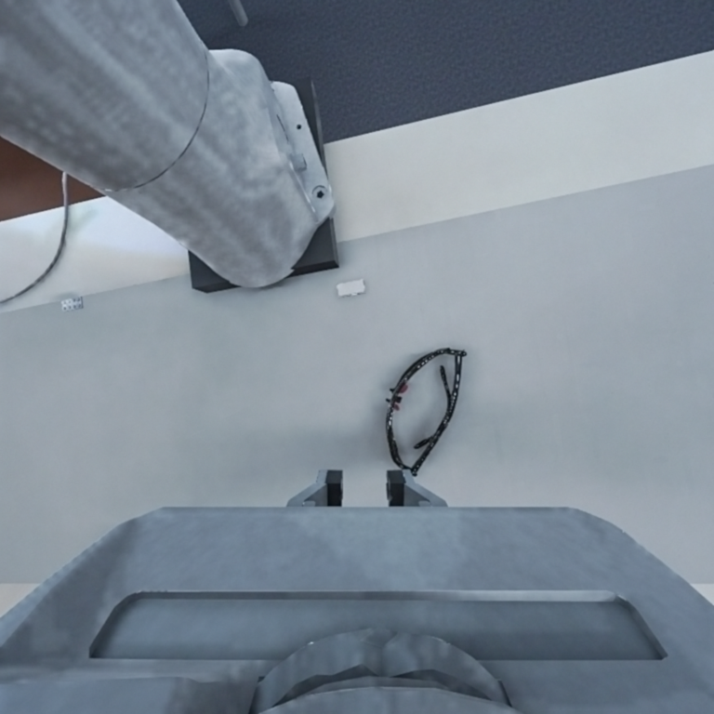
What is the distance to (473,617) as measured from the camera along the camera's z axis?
69 millimetres

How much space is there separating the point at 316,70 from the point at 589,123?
1334 millimetres

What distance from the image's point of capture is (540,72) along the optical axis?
36.72 inches

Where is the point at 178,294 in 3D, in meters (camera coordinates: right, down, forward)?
(-0.227, -0.080, 0.320)

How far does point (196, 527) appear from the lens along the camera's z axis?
0.097 m

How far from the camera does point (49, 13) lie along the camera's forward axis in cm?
8.5

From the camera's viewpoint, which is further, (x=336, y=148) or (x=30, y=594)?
(x=336, y=148)

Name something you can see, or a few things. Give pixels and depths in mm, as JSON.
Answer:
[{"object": "dark cable", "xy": [43, 274], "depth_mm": 352}]

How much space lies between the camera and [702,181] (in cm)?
23.6

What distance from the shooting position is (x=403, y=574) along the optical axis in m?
0.079

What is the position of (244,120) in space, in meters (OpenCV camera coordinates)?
(-0.077, -0.161, 0.171)

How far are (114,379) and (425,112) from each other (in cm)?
133.4

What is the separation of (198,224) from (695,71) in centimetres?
47.6

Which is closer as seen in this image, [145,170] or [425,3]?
[145,170]

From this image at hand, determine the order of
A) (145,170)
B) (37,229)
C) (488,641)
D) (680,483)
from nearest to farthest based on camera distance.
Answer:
(488,641) → (145,170) → (680,483) → (37,229)

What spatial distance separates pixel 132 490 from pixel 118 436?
7.2 cm

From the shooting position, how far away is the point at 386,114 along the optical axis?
1018mm

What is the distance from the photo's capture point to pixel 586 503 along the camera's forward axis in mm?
247
